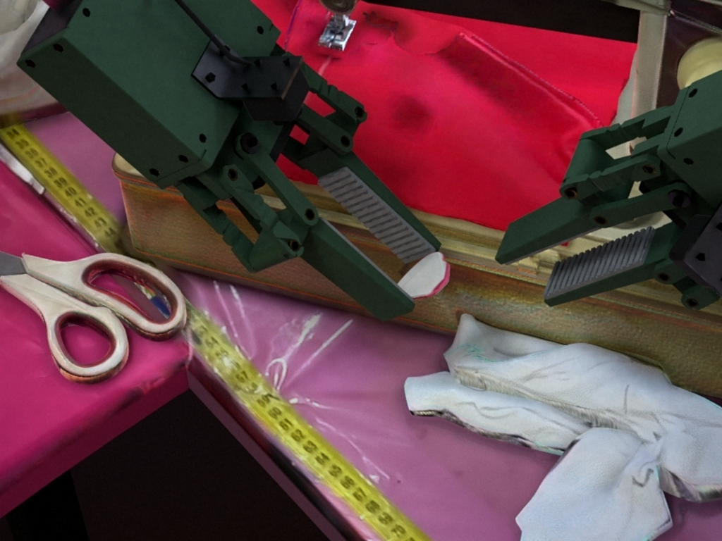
**What's the range from the camera to the white handled scissors at pixel [63, 283]? Answer in a sentence.**
The white handled scissors at pixel [63, 283] is at a depth of 123 centimetres.

**From where this photo was taken, how far away is the white cloth at pixel [605, 448]? Answer in a sentence.**
From where the picture was taken, the white cloth at pixel [605, 448] is about 115 centimetres away.

**Please report the distance between the lens and point [477, 226]. Answer in a sentence.**
Seen from the camera, point [477, 226] lies at a depth of 115 centimetres.

**I want to know how far point [237, 17] is from the camera. Answer in a sentence.**
The distance between the lens and point [237, 17] is 104 centimetres.

**Please estimate how far point [564, 360] lies from the white cloth at pixel [605, 448]. Answer in a sentence.**
Going straight from point [564, 360] to the white cloth at pixel [605, 448] covers 5 centimetres.

